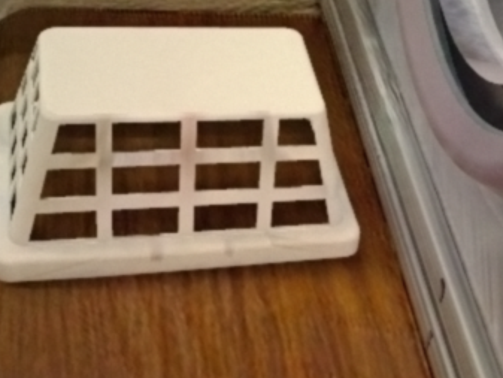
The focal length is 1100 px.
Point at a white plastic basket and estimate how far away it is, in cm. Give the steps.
Location: (255, 78)
Edges: (161, 26), (176, 270)
Span in pixels = sqrt((176 - 161)^2 + (270 - 26)^2) = 244 px
Real span: about 10.1 cm
Distance from the camera = focal length * real span / span in pixels = 1100 * 10.1 / 244 = 45.5 cm
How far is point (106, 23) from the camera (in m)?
0.57
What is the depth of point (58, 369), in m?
0.40
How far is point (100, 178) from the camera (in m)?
0.42
